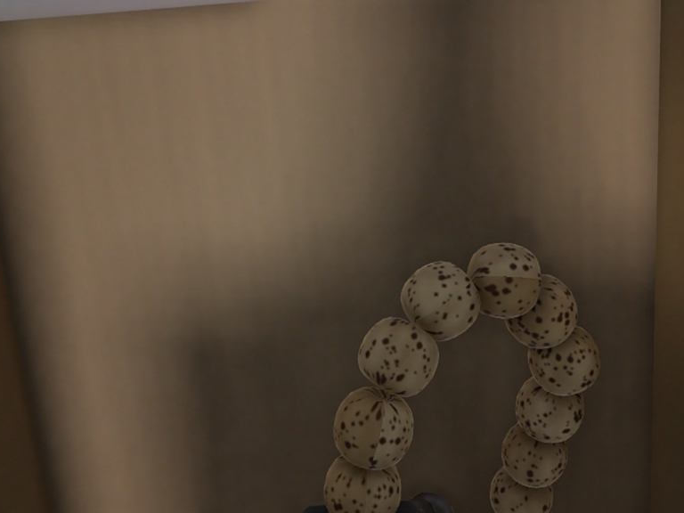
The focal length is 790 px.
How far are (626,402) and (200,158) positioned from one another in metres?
0.088

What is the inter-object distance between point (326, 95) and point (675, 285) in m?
0.066

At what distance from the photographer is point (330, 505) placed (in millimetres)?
97

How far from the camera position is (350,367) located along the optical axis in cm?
14.2

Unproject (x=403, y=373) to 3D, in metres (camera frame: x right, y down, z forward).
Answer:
(0.007, 0.014, 0.094)

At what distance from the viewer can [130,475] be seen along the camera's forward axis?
0.482ft

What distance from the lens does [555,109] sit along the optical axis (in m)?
0.131

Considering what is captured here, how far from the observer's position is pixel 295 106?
130 mm

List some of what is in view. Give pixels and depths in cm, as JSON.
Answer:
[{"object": "speckled bead bracelet", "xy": [368, 435], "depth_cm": 9.2}]

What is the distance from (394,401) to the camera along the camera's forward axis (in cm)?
9.6

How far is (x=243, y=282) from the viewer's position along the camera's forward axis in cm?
13.8

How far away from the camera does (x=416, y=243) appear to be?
0.137 metres

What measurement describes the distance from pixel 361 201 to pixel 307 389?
0.117 ft

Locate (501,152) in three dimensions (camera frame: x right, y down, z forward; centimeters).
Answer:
(2.7, -1.7, 13.3)

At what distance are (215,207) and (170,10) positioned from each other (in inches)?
1.27
